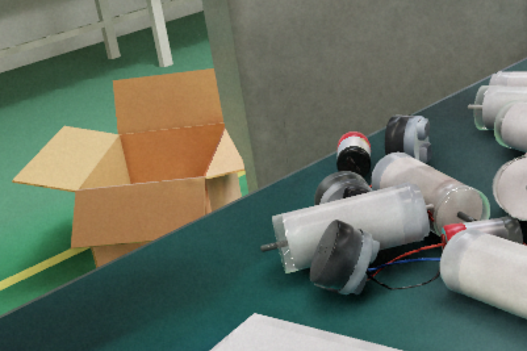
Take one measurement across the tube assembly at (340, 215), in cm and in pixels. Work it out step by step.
True size ≈ 5.1 cm
Edges: (274, 231), (423, 195)
Apparent size = √((423 − 274)² + (231 − 195)²) = 153 px
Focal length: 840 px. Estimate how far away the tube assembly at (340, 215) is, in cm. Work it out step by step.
Depth = focal length × true size ÷ apparent size = 840 × 5.1 ÷ 153 = 28.0 cm
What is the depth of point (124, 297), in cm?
29.6
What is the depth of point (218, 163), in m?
1.910
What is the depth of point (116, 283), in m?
0.307
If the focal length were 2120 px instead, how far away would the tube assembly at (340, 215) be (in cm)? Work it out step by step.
Depth = focal length × true size ÷ apparent size = 2120 × 5.1 ÷ 153 = 70.7 cm
